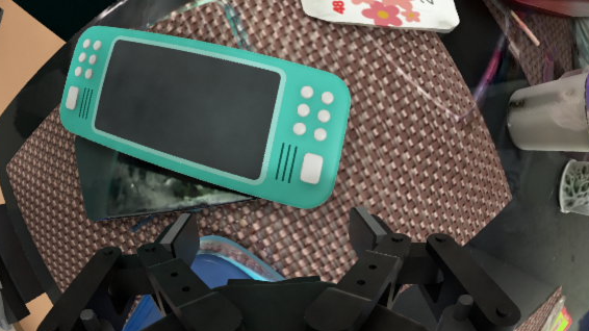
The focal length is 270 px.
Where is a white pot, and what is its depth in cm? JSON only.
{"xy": [585, 194], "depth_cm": 15.0}
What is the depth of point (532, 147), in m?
0.17
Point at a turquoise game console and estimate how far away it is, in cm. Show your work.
Position in the image: (118, 91)
Edges: (188, 175), (223, 45)
Size in the image = √((223 - 188)² + (175 - 45)²) = 135 px
Actual size ≈ 8.6 cm
Distance from the camera = focal length · actual size / size in the image = 270 · 8.6 / 135 = 17.2 cm
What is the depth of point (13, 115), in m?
0.19
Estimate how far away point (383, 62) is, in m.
0.19
